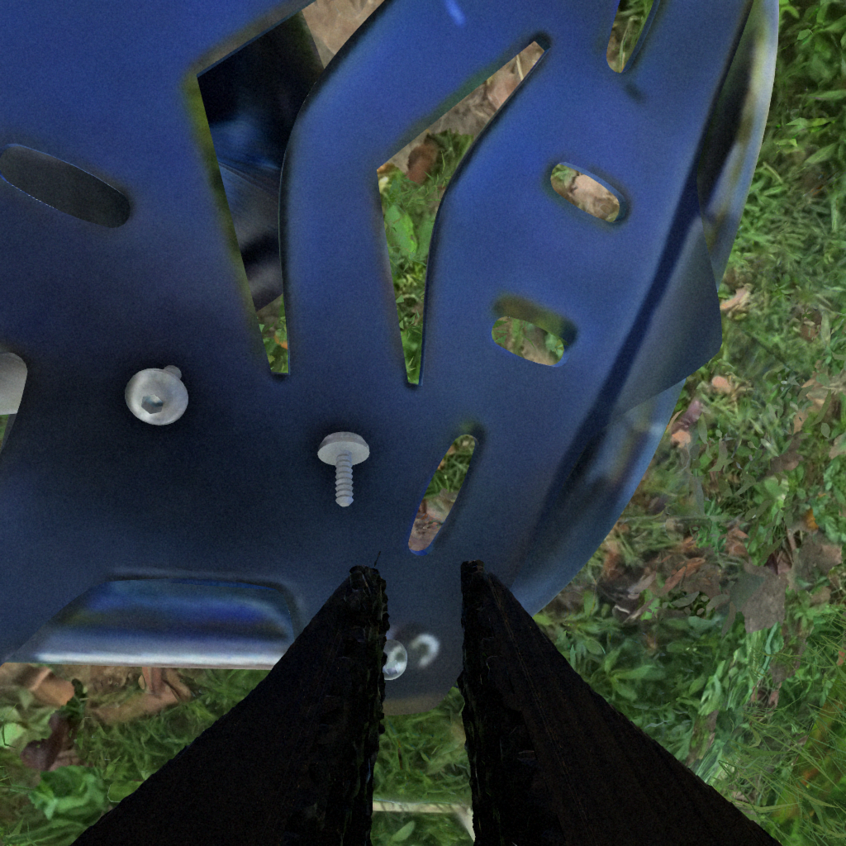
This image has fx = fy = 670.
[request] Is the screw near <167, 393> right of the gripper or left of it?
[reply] left
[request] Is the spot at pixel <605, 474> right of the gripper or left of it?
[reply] right
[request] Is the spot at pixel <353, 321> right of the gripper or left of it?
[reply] left
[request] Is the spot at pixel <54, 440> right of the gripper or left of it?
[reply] left
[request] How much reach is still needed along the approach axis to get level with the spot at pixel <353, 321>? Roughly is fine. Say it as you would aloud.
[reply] three inches
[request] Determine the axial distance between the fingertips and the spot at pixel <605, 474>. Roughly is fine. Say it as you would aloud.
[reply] three inches
